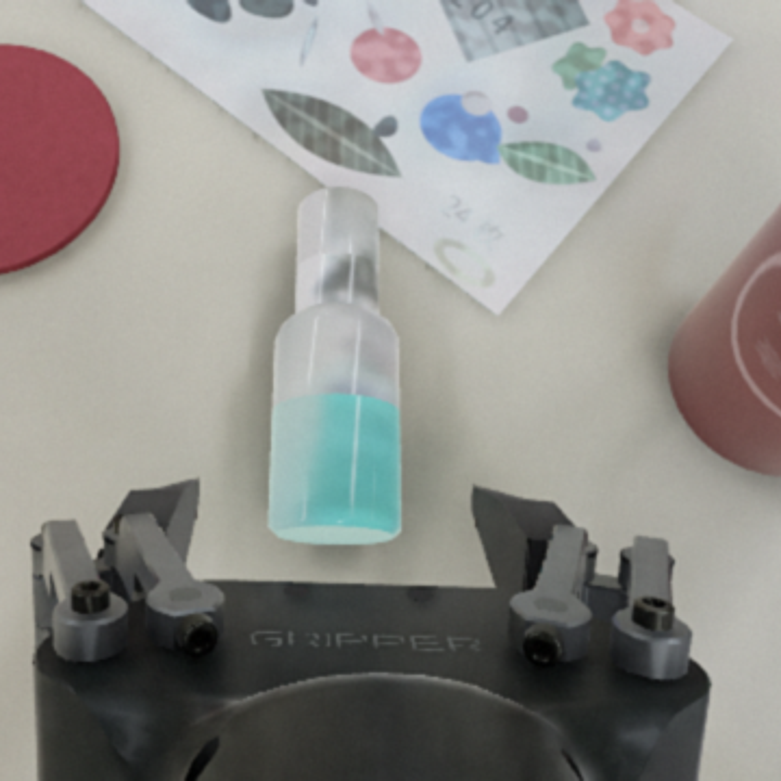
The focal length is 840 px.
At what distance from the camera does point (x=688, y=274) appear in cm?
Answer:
27.4
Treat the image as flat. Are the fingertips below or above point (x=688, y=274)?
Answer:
Below.
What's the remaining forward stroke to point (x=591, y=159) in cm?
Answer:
7.5
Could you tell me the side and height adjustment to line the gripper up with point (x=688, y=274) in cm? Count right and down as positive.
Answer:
11.8, -5.4
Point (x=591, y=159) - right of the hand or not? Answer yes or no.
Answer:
Yes.
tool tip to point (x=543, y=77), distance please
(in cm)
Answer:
17.1
